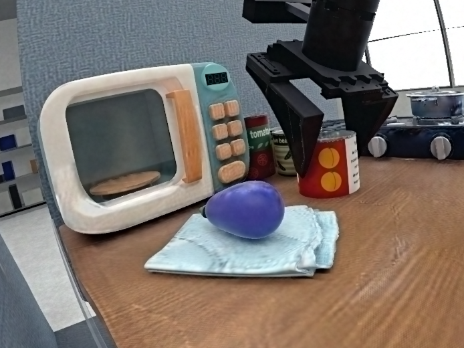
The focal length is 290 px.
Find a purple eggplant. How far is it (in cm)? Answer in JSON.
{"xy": [243, 201], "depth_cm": 17.9}
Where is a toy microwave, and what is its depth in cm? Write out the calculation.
Location: (161, 162)
Edges: (126, 71), (162, 214)
Apparent span = √((162 − 126)² + (214 − 71)²) = 147 px
Actual span ≈ 14.4 cm
Distance = focal length × actual span ÷ apparent span = 290 × 14.4 ÷ 147 = 28.4 cm
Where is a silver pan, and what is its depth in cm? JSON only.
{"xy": [446, 109], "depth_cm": 30.7}
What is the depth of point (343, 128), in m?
0.422
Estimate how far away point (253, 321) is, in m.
0.123
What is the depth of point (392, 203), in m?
0.218
